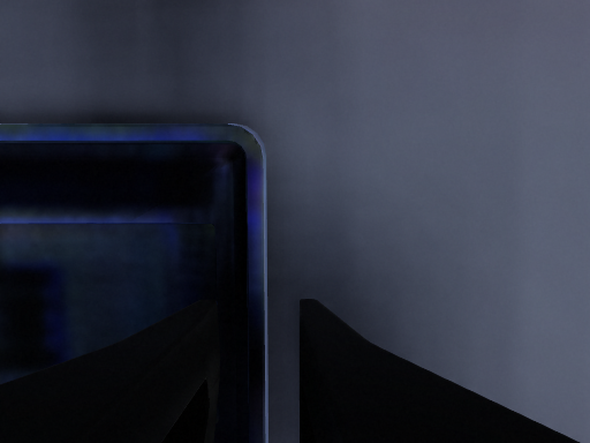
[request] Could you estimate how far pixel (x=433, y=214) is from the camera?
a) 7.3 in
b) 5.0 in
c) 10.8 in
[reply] b)
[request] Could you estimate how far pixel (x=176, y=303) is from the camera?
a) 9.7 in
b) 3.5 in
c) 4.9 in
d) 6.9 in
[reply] c)
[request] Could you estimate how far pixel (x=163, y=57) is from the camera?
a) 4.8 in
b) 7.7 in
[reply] a)
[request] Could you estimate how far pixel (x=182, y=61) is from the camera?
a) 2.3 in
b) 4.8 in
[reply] b)
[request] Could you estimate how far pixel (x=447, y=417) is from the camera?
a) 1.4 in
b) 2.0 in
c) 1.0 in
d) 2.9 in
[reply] b)
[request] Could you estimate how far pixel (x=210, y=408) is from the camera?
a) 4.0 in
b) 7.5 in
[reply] a)
